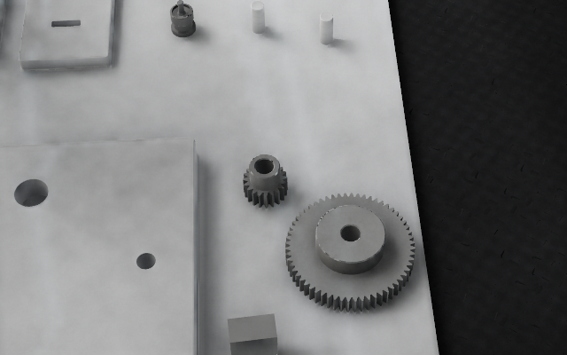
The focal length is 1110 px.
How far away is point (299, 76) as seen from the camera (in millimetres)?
616

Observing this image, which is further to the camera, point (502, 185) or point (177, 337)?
point (502, 185)

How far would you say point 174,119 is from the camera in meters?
0.599

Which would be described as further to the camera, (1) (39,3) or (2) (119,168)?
(1) (39,3)

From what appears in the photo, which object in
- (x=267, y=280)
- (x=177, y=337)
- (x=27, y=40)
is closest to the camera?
(x=177, y=337)

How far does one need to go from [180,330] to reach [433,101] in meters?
0.202

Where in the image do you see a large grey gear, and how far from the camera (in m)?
[327,244], 0.525 m

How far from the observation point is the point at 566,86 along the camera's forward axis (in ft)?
2.016

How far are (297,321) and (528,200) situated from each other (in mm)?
140

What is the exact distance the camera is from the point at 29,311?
0.513m

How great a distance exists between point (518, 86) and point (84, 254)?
256 mm

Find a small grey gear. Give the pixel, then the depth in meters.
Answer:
(257, 179), 0.551 meters

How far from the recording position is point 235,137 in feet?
1.939

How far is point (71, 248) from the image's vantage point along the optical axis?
1.752 feet

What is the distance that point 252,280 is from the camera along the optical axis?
53.8 centimetres

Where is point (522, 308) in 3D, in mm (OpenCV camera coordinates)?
(115, 63, 534)

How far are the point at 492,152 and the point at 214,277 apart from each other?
0.165m

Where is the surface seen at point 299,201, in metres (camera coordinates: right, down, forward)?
(0.008, 0.012, 0.565)

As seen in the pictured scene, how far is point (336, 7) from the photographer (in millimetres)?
648
